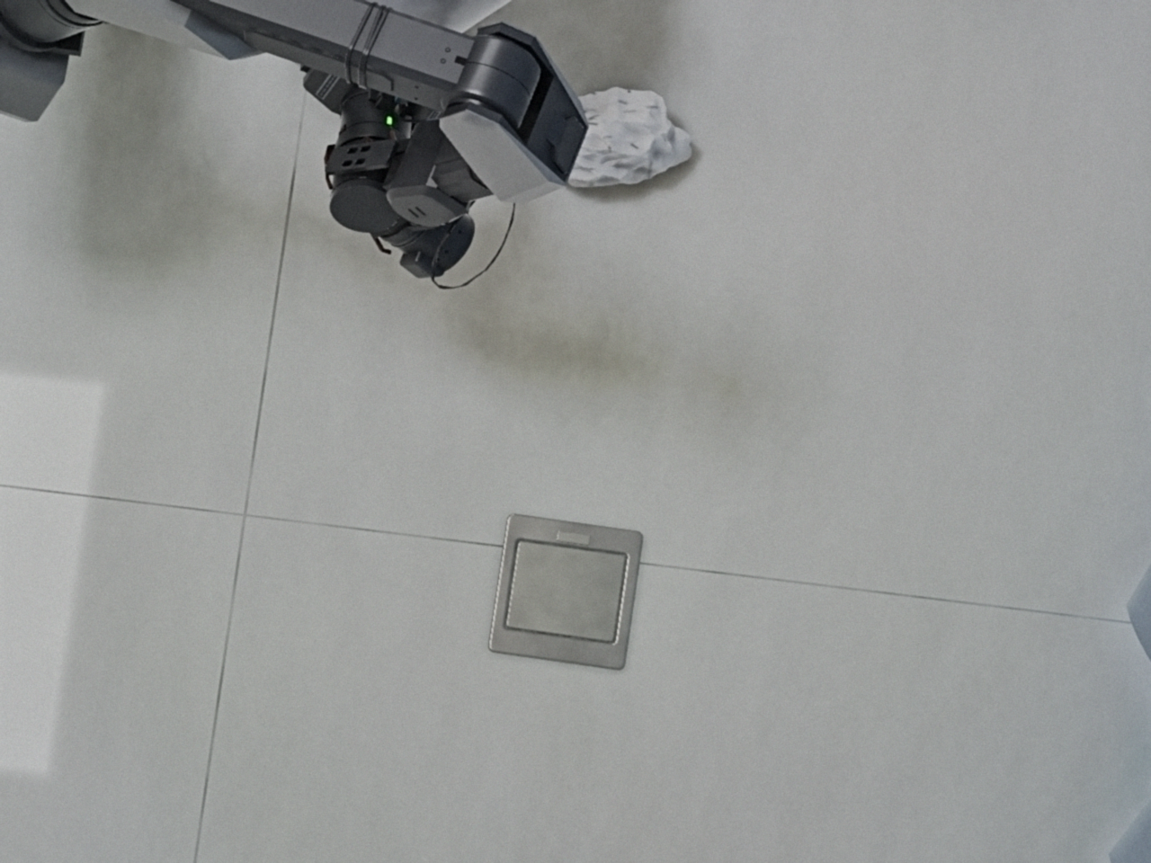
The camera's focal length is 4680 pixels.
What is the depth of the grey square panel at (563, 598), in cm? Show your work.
Physical size ~ 12.1 cm
Edge pixels: (555, 661), (575, 522)
Size in the image = sqrt((575 - 555)**2 + (661 - 522)**2) = 140 px
Depth = focal length * physical size / size in the image = 4680 * 12.1 / 140 = 404.5 cm
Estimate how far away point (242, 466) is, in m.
3.982
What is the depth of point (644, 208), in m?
4.040
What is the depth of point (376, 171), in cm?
372.1
